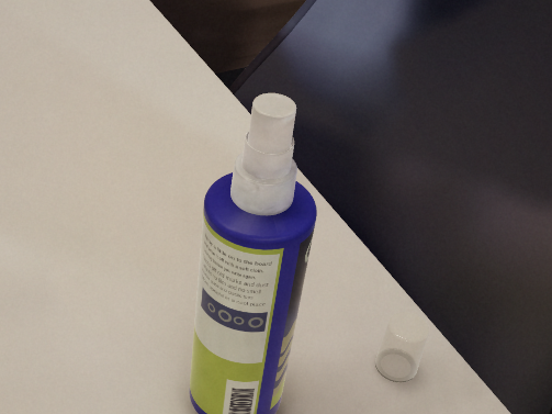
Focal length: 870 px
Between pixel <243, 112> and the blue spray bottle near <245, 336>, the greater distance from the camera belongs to pixel <243, 112>.
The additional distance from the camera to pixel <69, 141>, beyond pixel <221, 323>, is 22.8 centimetres.
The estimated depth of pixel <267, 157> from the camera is 35.7 centimetres.
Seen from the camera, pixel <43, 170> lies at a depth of 60.1 centimetres.
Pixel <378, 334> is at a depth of 52.2 centimetres.
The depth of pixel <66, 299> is 51.2 centimetres.
